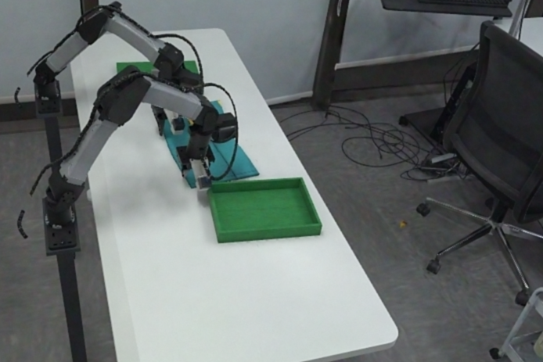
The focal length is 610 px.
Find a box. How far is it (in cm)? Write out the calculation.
Pixel: (278, 213)
Edges: (211, 213), (313, 205)
Size in the image = sqrt((313 - 211)^2 + (213 - 205)^2) = 102 px
Real size: about 29.4 cm
Distance = focal length * real size / size in the image = 610 * 29.4 / 102 = 175.8 cm
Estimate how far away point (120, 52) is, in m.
2.371
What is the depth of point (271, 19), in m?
3.125
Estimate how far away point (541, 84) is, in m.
2.023
